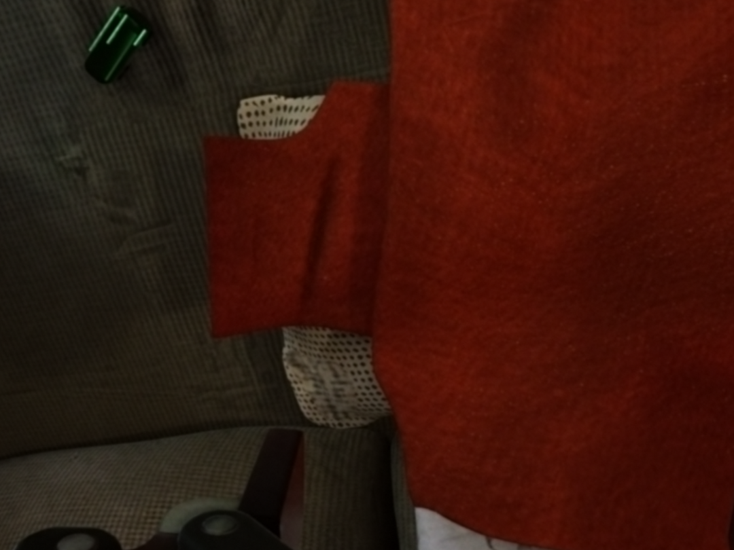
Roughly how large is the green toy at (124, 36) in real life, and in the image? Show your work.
Actual size ≈ 5.9 cm
Edge pixels: (95, 79), (141, 13)
Apparent size = √((141 − 95)² + (79 − 13)²) = 80 px
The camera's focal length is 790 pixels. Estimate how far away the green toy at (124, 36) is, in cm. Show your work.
Distance from the camera = focal length × actual size / apparent size = 790 × 5.9 / 80 = 58.3 cm
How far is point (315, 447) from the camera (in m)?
0.73
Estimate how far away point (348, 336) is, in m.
0.57
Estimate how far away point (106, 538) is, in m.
0.11
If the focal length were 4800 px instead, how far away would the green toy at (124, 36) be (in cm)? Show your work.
Distance from the camera = focal length × actual size / apparent size = 4800 × 5.9 / 80 = 354.0 cm
